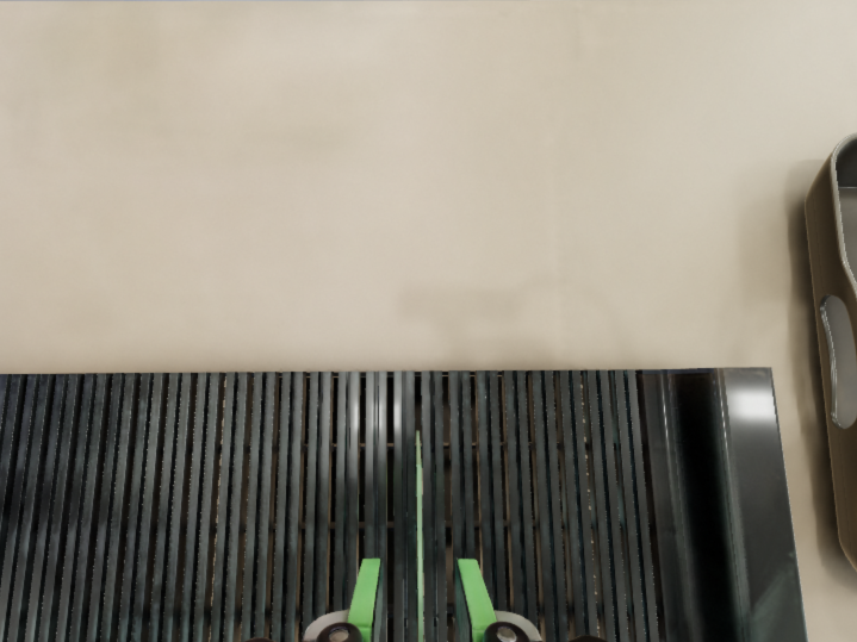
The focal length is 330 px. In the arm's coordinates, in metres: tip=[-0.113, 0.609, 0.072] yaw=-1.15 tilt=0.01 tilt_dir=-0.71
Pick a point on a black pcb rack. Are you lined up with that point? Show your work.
Black pcb rack: at (106, 617)
Spot straight below the gripper: (417, 548)
Gap right in the image ≈ -0.160 m
Gap up in the image ≈ -0.044 m
Image right, in the arm's axes = (cos(yaw), sin(yaw)) = (cos(-1.15), sin(-1.15)) = (0.408, -0.913)
Image up, in the arm's axes = (-sin(yaw), cos(yaw)) = (0.913, 0.408)
Move = gap right × image right + gap up × image up = -0.160 × (0.408, -0.913) + (-0.044) × (0.913, 0.408) = (-0.105, 0.128) m
Goal = tip + move = (-0.113, 0.609) + (-0.105, 0.128) = (-0.218, 0.737) m
Distance to move = √((-0.105)² + 0.128²) = 0.166 m
Lined up (within 0.02 m)? 0.166 ≥ 0.02, so no
